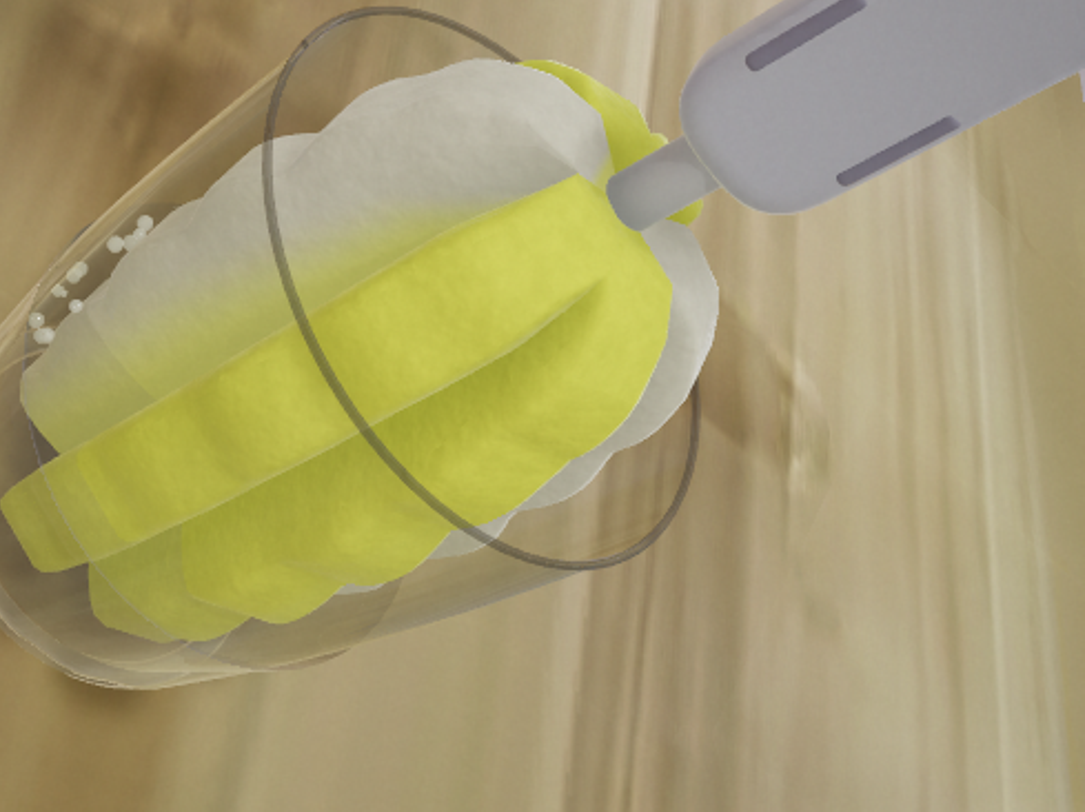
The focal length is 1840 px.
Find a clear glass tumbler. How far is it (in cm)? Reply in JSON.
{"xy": [107, 529], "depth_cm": 22.4}
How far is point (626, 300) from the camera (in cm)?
20.0
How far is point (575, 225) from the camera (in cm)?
19.9
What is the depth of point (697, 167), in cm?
19.9
